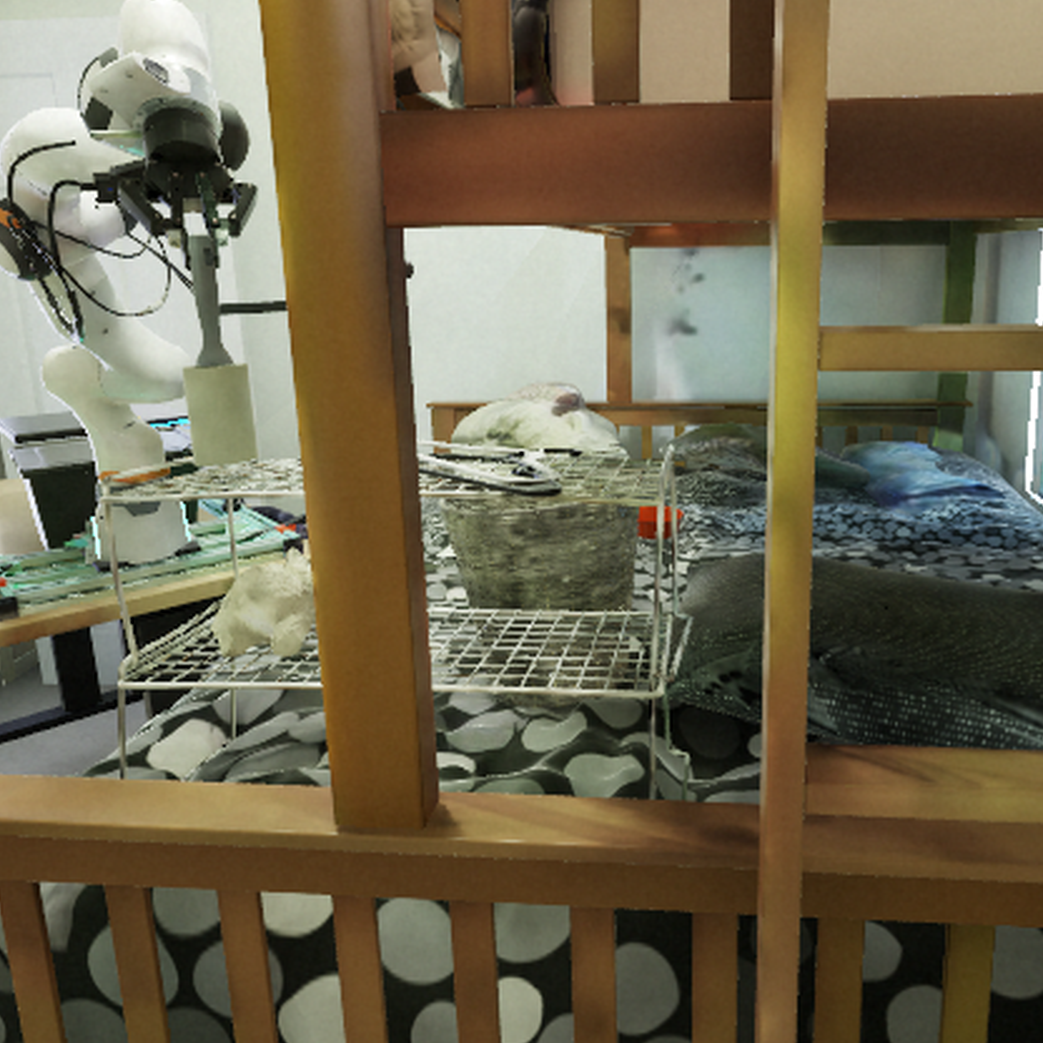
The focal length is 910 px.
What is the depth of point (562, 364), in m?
2.849
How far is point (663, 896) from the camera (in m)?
0.709
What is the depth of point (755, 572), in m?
1.367
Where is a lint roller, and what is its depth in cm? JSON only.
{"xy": [229, 427], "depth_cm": 92.9}
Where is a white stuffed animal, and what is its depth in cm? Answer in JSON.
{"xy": [274, 607], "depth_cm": 95.7}
